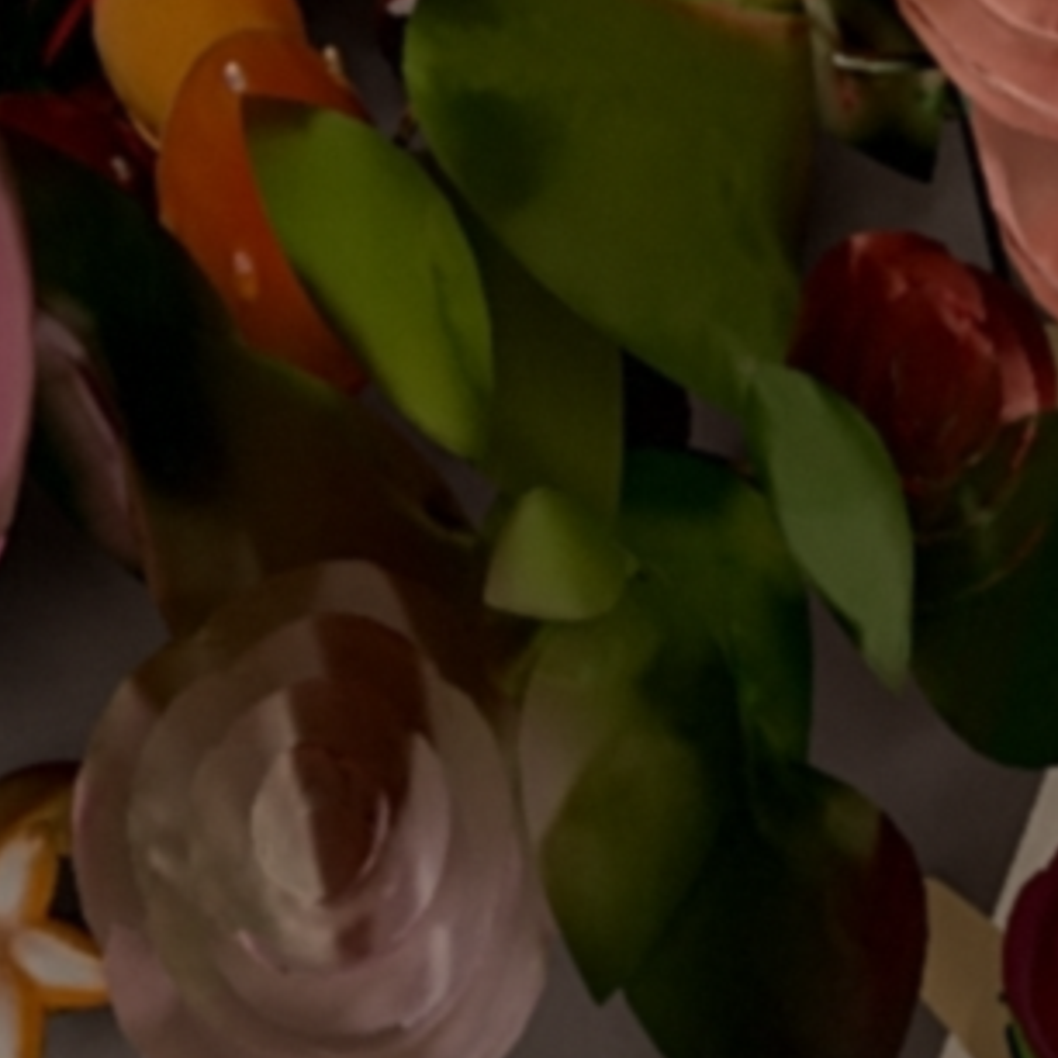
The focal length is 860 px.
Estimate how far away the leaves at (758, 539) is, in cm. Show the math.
Actual size ≈ 17.3 cm
Edges: (632, 1011), (837, 246)
Size in the image = √((837 − 632)² + (1011 − 246)²) = 792 px
Distance from the camera = focal length × actual size ÷ size in the image = 860 × 17.3 ÷ 792 = 18.8 cm
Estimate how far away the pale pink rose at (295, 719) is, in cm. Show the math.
Actual size ≈ 8.4 cm
Edges: (87, 754), (500, 685)
Size in the image = √((500 − 87)² + (754 − 685)²) = 419 px
Distance from the camera = focal length × actual size ÷ size in the image = 860 × 8.4 ÷ 419 = 17.2 cm
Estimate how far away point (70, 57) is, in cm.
20.8
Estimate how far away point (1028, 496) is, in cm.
19.5
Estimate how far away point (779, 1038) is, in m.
0.209
